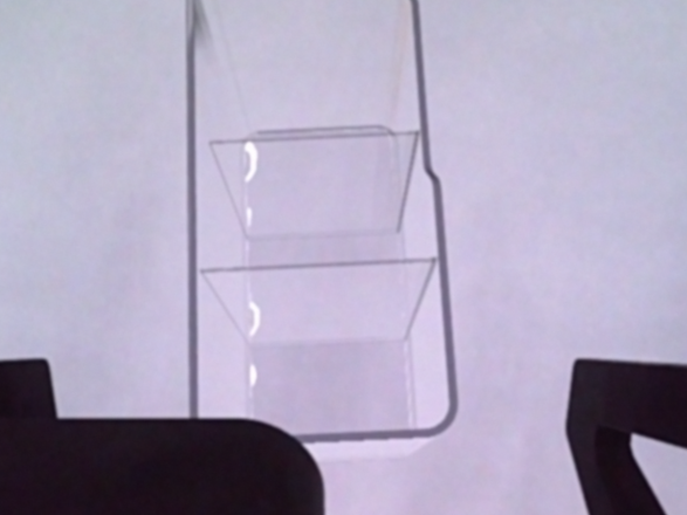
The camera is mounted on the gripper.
(1) Sideways and up-down adjustment to point the claw at pixel (526, 124) in cm?
Solution: right: 7.7 centimeters, then up: 2.6 centimeters
(2) Are my fingertips within 10 centimeters of pixel (512, 8)? (yes/no)
Solution: no
(3) Advance the TCP 8.9 centimeters along its approach direction: would it remain short of pixel (526, 124)? (yes/no)
Solution: yes
